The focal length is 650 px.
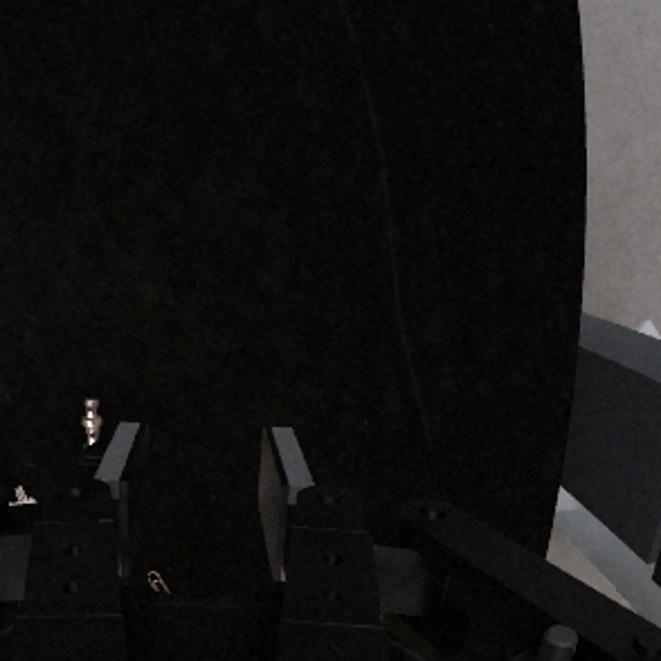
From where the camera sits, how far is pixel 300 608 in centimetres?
7.3

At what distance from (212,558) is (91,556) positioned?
33.3 cm

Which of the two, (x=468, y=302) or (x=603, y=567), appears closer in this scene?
(x=468, y=302)

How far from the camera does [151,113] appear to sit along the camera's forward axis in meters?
0.329

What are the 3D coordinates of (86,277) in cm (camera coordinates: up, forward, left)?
(3.0, 34.0, 13.5)

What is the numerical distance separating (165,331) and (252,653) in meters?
0.297

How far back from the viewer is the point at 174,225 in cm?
34.4

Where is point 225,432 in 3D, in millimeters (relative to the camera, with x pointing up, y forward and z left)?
(-60, 372, 61)

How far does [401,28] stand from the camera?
34.5 cm

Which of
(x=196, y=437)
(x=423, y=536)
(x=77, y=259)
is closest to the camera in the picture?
(x=423, y=536)

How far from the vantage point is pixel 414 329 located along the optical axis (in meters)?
0.380

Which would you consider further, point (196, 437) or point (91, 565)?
point (196, 437)

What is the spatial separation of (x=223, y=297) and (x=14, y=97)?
6.53 inches

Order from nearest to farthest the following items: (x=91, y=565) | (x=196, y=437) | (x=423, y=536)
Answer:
(x=91, y=565), (x=423, y=536), (x=196, y=437)

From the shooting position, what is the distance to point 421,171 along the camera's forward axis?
363 millimetres

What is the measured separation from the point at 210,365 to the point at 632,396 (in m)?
0.356

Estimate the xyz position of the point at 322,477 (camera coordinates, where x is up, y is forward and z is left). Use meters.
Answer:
(-0.032, 0.136, 0.001)

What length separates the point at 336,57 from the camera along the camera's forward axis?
342 mm

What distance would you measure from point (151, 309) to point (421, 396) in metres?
0.169

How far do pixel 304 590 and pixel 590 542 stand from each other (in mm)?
805

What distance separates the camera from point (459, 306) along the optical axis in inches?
15.08

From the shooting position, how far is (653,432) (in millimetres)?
473
